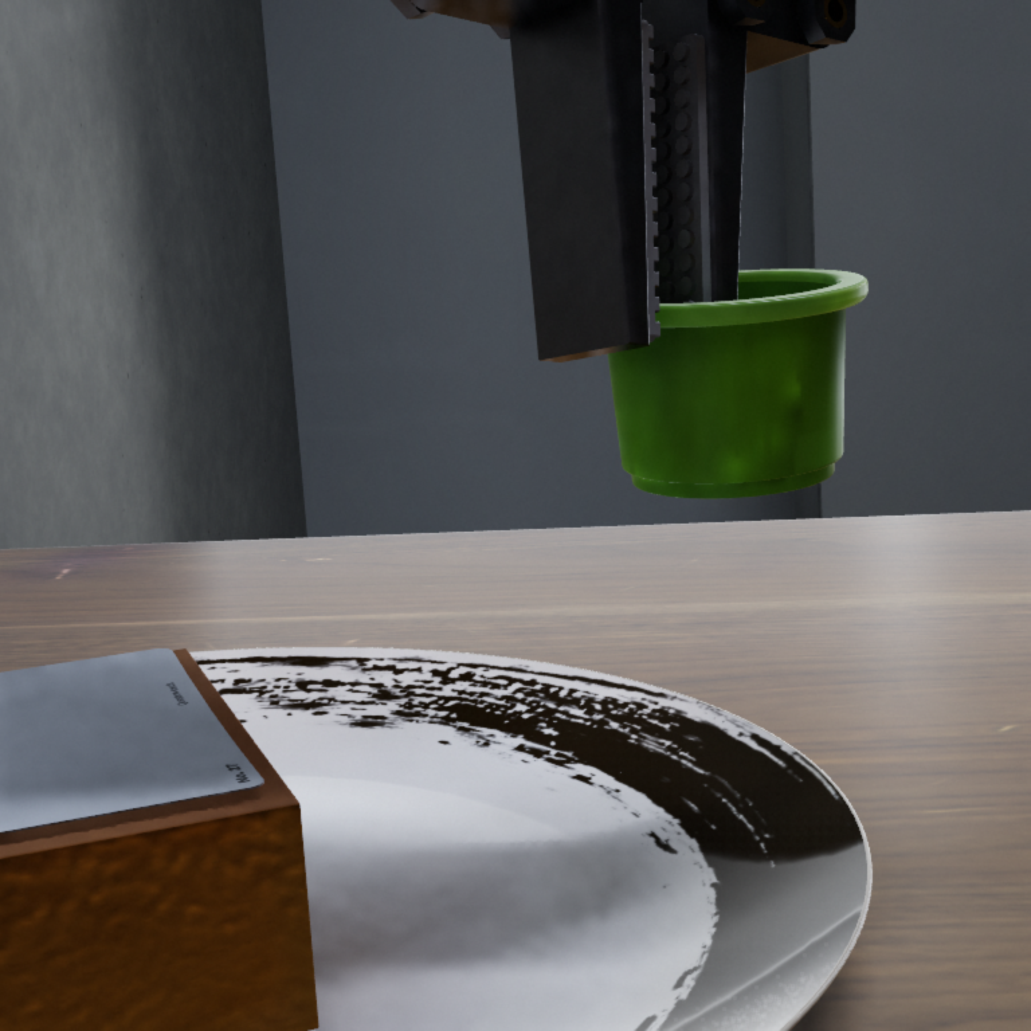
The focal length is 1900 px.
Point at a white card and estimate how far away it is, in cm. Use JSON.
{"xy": [156, 751], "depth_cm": 30.8}
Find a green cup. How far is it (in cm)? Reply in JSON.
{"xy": [733, 416], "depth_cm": 31.9}
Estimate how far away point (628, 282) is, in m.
0.307
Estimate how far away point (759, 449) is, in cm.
32.1
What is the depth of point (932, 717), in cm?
43.3
